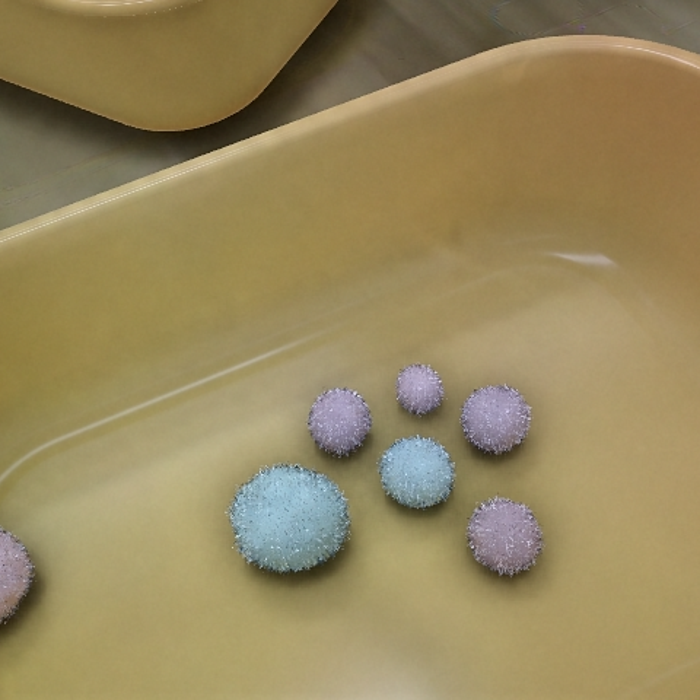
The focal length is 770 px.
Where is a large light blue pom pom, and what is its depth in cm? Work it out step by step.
Pixel: (312, 524)
Edge pixels: (234, 532), (345, 502)
Span in the image = √((345 − 234)² + (532 − 502)²) = 115 px
Real span ≈ 2.9 cm
Distance from the camera = focal length × real span ÷ span in the image = 770 × 2.9 ÷ 115 = 19.4 cm
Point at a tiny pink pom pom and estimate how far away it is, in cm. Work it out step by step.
Pixel: (410, 387)
Edge pixels: (414, 363), (422, 411)
Span in the image = √((422 − 414)² + (411 − 363)²) = 49 px
Real span ≈ 1.4 cm
Distance from the camera = focal length × real span ÷ span in the image = 770 × 1.4 ÷ 49 = 22.0 cm
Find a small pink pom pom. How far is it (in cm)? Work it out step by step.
Pixel: (490, 411)
Edge pixels: (468, 438), (520, 397)
Span in the image = √((520 − 468)² + (438 − 397)²) = 66 px
Real span ≈ 1.7 cm
Distance from the camera = focal length × real span ÷ span in the image = 770 × 1.7 ÷ 66 = 19.8 cm
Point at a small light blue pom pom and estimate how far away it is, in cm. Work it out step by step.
Pixel: (414, 460)
Edge pixels: (405, 437), (430, 506)
Span in the image = √((430 − 405)² + (506 − 437)²) = 73 px
Real span ≈ 1.8 cm
Distance from the camera = focal length × real span ÷ span in the image = 770 × 1.8 ÷ 73 = 19.0 cm
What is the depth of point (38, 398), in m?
0.223
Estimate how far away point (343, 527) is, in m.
0.185
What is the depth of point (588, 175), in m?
0.225
